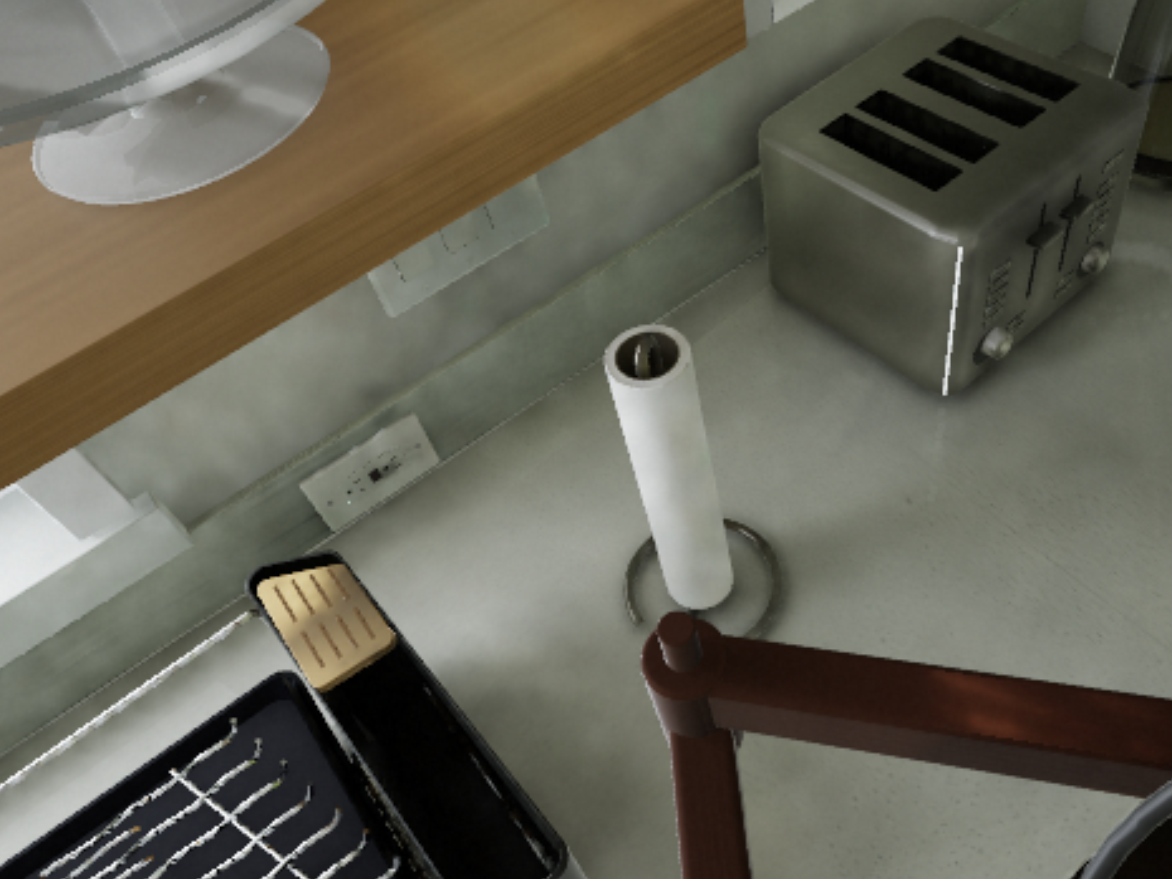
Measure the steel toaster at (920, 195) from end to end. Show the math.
Real span: about 36.5 cm
Edges: (759, 133), (1106, 267)
Apparent span = sqrt((1106 - 759)^2 + (267 - 133)^2) = 372 px
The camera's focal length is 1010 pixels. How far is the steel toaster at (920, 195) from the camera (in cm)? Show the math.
Depth = focal length * real span / apparent span = 1010 * 36.5 / 372 = 99.1 cm
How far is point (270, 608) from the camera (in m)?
0.715
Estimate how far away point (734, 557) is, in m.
0.900
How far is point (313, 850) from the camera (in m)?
0.735
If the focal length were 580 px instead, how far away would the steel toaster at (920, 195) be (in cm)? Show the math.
Depth = focal length * real span / apparent span = 580 * 36.5 / 372 = 56.9 cm
